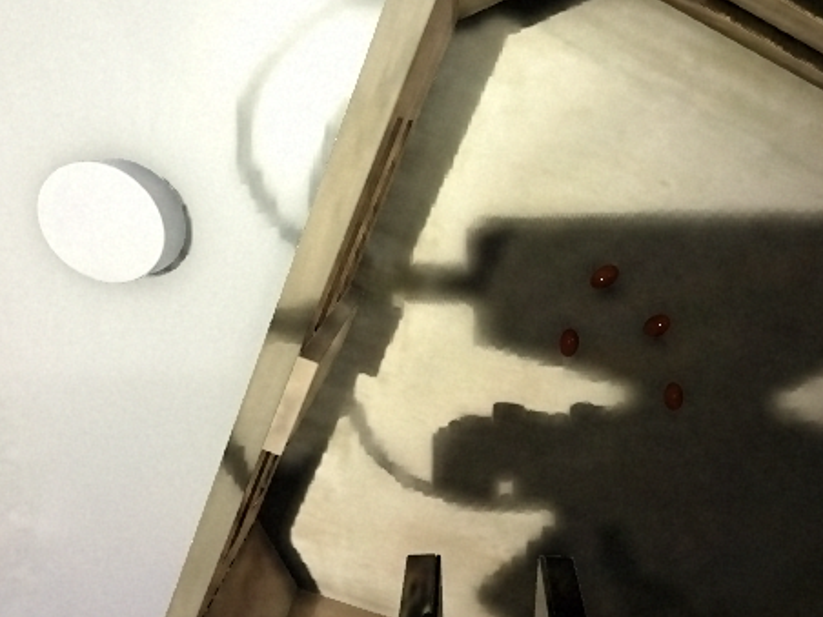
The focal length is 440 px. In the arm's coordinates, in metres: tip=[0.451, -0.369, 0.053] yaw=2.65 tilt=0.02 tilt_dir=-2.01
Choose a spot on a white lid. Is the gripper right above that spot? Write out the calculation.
White lid: at (110, 210)
Spot straight below the gripper: (479, 399)
Error right in the picture: about -0.117 m
Error up in the picture: about 0.073 m
Picture right, in the arm's axes = (cos(yaw), sin(yaw)) = (cos(2.65), sin(2.65)) = (-0.882, 0.472)
Picture up, in the arm's axes = (-sin(yaw), cos(yaw)) = (-0.472, -0.882)
Move = error right * picture right + error up * picture up = -0.117 * (-0.882, 0.472) + 0.073 * (-0.472, -0.882) = (0.069, -0.120) m
Target = tip + move = (0.451, -0.369) + (0.069, -0.120) = (0.520, -0.489) m
Distance to move = sqrt(0.069^2 + (-0.120)^2) = 0.138 m
Lined up (within 0.02 m)? 0.138 >= 0.02, so no
